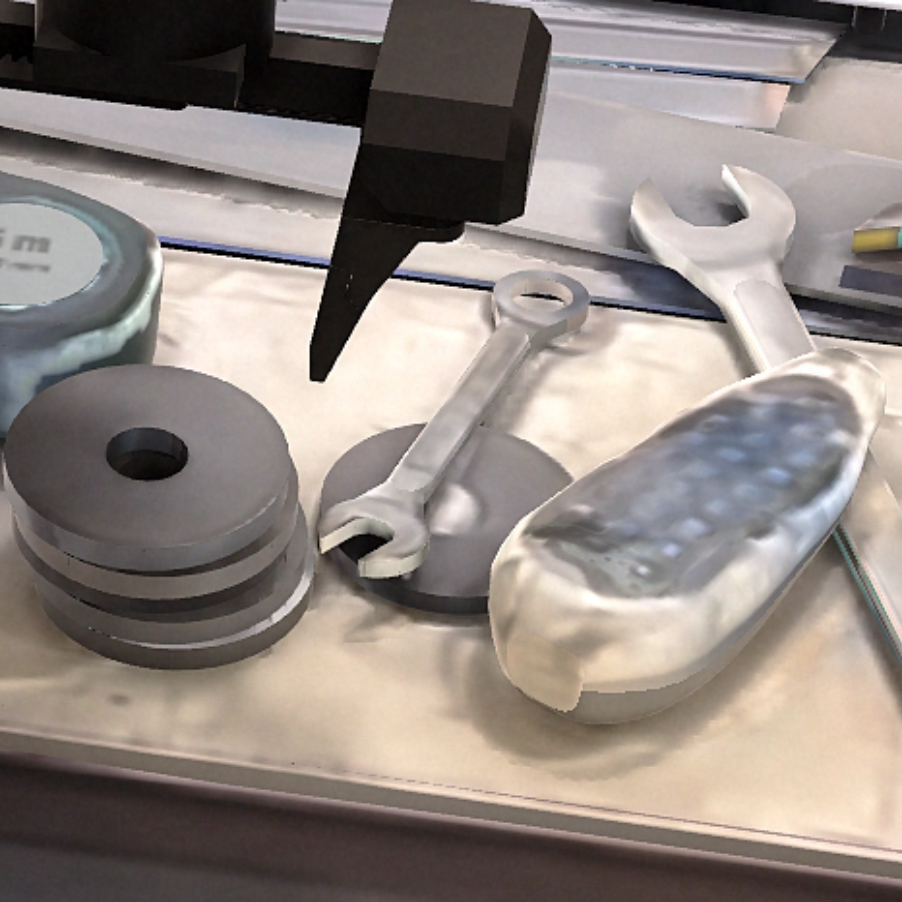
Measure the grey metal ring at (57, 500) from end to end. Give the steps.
Physical size: about 7.4 cm
Opposite edges: (4, 467), (290, 467)
Size in pixels = 290 - 4 = 286 px
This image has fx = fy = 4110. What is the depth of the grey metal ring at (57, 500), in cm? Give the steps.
Distance = focal length * physical size / size in pixels = 4110 * 7.4 / 286 = 106.3 cm
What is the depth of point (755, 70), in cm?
130.3
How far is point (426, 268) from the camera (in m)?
1.21
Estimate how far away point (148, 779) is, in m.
1.04
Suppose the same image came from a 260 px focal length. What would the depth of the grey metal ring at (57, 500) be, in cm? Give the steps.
Distance = focal length * physical size / size in pixels = 260 * 7.4 / 286 = 6.7 cm
